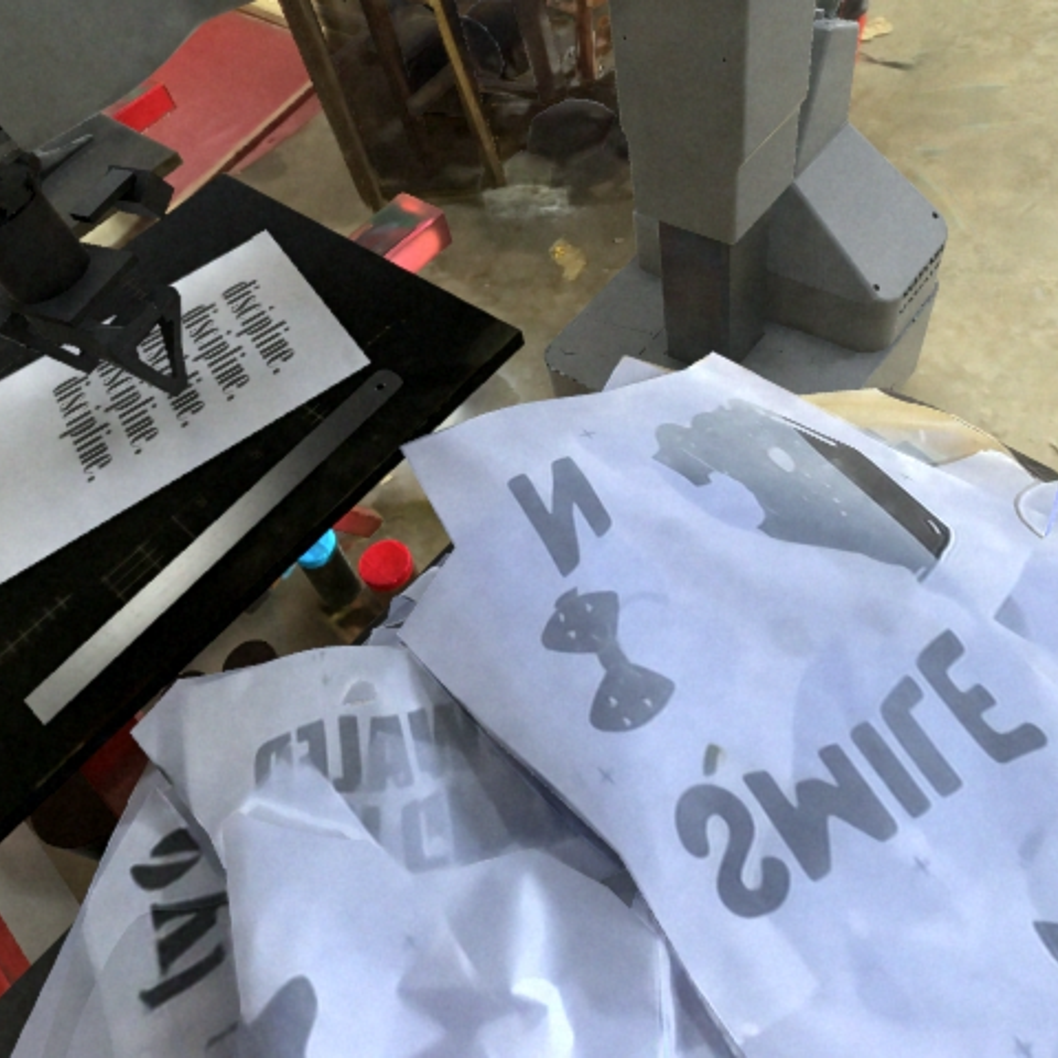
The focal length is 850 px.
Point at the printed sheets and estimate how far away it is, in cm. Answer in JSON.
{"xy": [366, 783], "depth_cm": 38.7}
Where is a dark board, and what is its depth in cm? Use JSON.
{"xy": [5, 1015], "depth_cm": 42.4}
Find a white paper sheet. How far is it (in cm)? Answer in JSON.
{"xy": [93, 430], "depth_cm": 64.2}
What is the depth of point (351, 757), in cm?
39.2
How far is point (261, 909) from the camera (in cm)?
37.2
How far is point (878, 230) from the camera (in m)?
1.279
